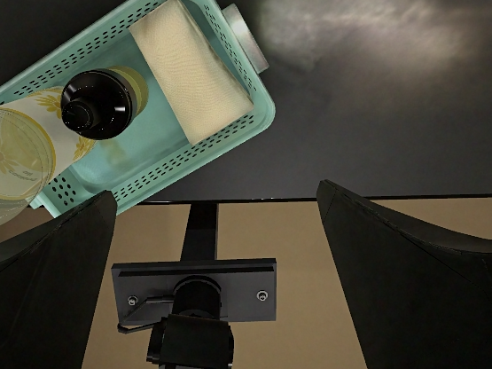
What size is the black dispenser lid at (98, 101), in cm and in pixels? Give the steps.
Actual size ~ 6.5 cm
Opposite edges: (98, 68), (98, 140)
Apparent size = 140 - 68 = 72 px
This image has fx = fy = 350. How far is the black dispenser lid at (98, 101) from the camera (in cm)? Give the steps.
Distance from the camera = focal length * actual size / apparent size = 350 * 6.5 / 72 = 31.6 cm
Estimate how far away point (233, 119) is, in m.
0.40
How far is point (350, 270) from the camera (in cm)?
12.1
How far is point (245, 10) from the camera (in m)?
0.39
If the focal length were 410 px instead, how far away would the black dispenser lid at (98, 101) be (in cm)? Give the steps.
Distance from the camera = focal length * actual size / apparent size = 410 * 6.5 / 72 = 37.0 cm
